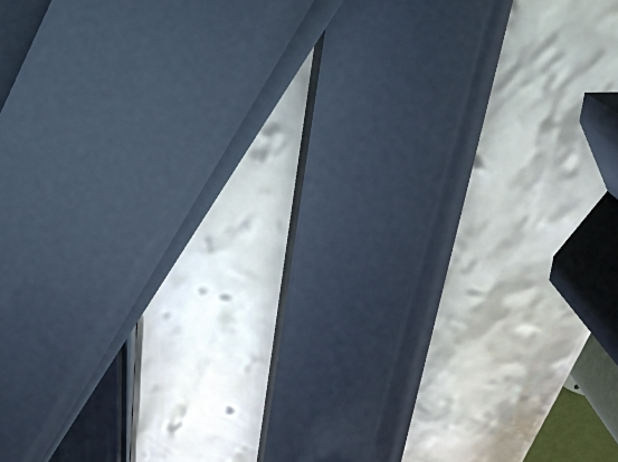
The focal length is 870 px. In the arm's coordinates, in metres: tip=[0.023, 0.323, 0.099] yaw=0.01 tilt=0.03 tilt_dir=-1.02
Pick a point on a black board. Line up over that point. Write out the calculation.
Black board: at (10, 350)
Where the gripper would land: (198, 18)
Error right in the picture: about -0.050 m
Error up in the picture: about -0.083 m
Picture right, in the arm's axes = (cos(yaw), sin(yaw)) = (cos(0.01), sin(0.01)) = (1.000, 0.010)
Picture up, in the arm's axes = (-sin(yaw), cos(yaw)) = (-0.010, 1.000)
Move = error right * picture right + error up * picture up = -0.050 * (1.000, 0.010) + (-0.083) * (-0.010, 1.000) = (-0.049, -0.084) m
Goal = tip + move = (0.023, 0.323) + (-0.049, -0.084) = (-0.026, 0.239) m
Length of the move = sqrt((-0.049)^2 + (-0.084)^2) = 0.097 m
Lined up before the move (within 0.02 m)? 0.097 >= 0.02, so no
